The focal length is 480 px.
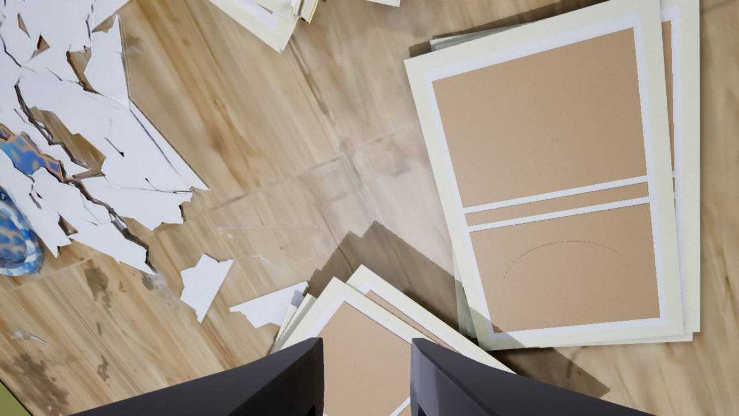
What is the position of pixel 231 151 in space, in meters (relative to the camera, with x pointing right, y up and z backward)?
(-0.120, 0.049, -0.415)

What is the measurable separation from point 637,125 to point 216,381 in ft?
1.12

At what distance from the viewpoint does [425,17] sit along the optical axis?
33.5 centimetres

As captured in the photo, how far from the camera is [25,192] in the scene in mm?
482

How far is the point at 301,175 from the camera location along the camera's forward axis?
410 millimetres

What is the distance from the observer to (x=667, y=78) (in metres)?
0.31

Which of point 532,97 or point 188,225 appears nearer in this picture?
point 532,97

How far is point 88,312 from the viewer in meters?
0.55

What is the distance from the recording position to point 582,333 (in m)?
0.40

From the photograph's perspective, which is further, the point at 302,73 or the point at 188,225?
the point at 188,225

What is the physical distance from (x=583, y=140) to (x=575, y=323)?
0.16 meters

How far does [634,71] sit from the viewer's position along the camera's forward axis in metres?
0.31

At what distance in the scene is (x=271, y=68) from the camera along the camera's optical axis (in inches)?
14.78

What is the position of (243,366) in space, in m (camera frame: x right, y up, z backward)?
(-0.017, -0.021, -0.064)

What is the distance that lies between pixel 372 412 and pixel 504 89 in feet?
1.03

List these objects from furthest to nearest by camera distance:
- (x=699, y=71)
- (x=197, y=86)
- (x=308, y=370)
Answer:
1. (x=197, y=86)
2. (x=699, y=71)
3. (x=308, y=370)

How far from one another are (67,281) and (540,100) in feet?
1.70
